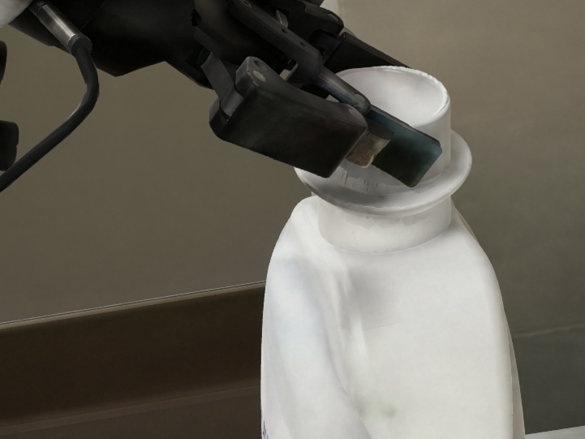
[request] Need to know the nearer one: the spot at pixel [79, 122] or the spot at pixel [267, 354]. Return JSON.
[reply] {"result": "spot at pixel [79, 122]"}
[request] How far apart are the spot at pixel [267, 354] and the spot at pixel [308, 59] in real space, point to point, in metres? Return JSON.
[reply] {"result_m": 0.17}
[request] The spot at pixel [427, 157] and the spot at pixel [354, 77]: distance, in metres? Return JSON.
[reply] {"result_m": 0.06}
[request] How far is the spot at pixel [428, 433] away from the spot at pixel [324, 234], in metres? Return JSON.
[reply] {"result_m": 0.10}
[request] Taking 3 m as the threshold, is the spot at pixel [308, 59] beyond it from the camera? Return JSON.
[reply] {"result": false}
